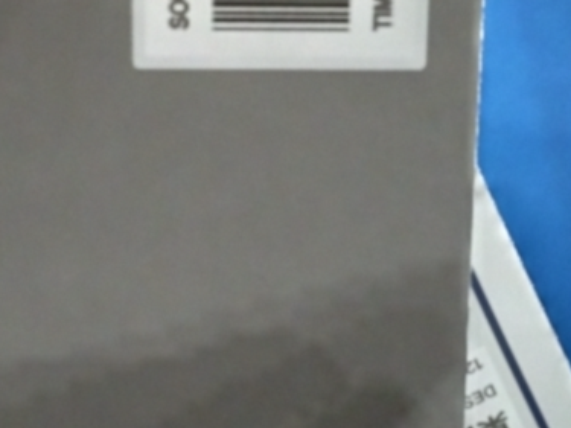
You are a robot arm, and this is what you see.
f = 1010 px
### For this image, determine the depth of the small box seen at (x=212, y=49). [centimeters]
11.9 cm

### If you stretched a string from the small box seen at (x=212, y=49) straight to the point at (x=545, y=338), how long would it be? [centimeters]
14.8 cm

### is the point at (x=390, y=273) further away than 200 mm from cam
no

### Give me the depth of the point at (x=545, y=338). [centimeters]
24.1 cm

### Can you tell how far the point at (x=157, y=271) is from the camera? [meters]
0.120 m

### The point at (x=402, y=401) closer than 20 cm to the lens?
yes

